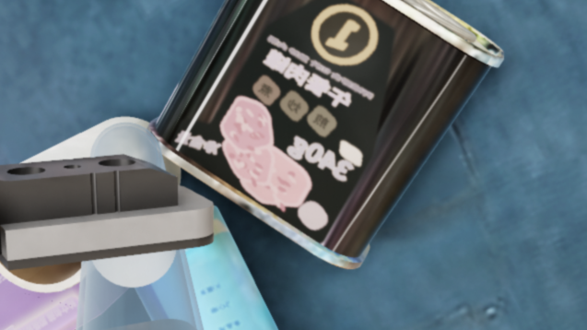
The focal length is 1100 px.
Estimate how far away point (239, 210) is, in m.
0.460
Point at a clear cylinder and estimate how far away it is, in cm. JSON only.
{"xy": [158, 300], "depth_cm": 16.3}
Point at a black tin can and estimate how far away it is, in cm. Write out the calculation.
Position in the image: (357, 90)
Endpoints: (211, 24), (425, 161)
Apparent span = √((425 - 211)² + (161 - 24)²) = 254 px
Physical span ≈ 9.1 cm
Distance from the camera = focal length · physical span / apparent span = 1100 · 9.1 / 254 = 39.4 cm
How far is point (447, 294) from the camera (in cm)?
44.8
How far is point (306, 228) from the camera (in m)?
0.403
